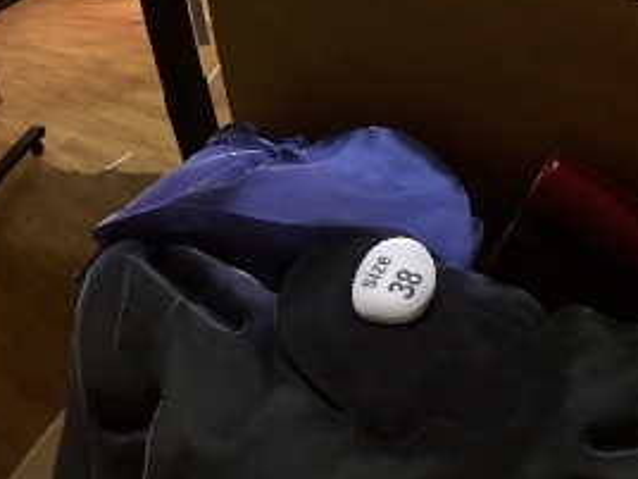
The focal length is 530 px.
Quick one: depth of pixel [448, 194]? 26.3 centimetres
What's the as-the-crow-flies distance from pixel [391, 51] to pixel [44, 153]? 162.5 centimetres
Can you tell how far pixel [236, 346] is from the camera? 20.9 centimetres
